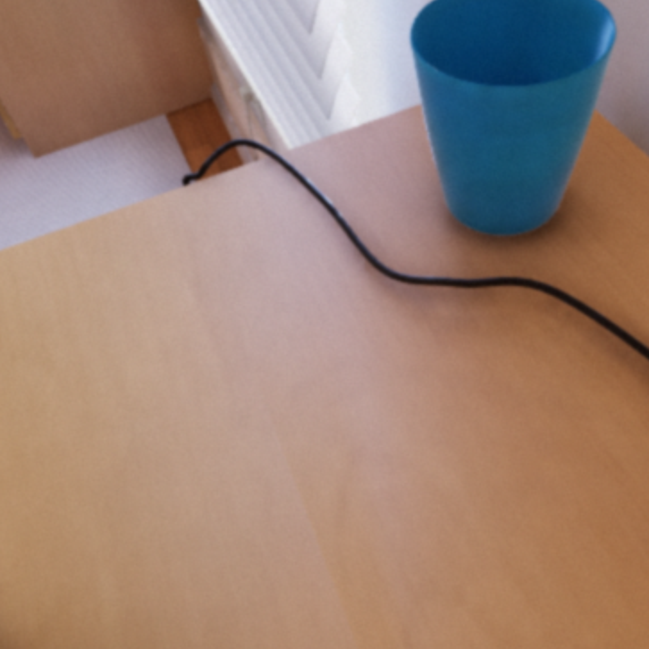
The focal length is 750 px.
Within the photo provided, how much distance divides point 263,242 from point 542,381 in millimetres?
140

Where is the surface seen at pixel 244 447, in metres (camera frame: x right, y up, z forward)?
(-0.029, -0.045, 0.276)

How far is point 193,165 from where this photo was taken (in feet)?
5.380

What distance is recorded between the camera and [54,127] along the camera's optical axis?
5.520ft

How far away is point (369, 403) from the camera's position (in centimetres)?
28.0

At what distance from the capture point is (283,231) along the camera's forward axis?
343mm

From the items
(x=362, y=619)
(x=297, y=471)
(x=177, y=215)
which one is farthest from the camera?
(x=177, y=215)

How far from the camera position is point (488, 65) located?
319 mm

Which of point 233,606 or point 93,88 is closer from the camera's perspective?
point 233,606

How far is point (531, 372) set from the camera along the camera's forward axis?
0.911 feet

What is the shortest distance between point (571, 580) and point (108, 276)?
22.8cm

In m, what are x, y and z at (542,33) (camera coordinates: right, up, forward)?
(0.091, 0.122, 0.302)

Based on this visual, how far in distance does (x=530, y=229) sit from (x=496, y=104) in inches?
3.09

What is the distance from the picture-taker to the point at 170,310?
1.059 ft

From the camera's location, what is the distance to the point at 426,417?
273 millimetres

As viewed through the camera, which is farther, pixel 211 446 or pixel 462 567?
pixel 211 446

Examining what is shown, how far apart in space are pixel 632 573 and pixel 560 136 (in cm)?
15.2
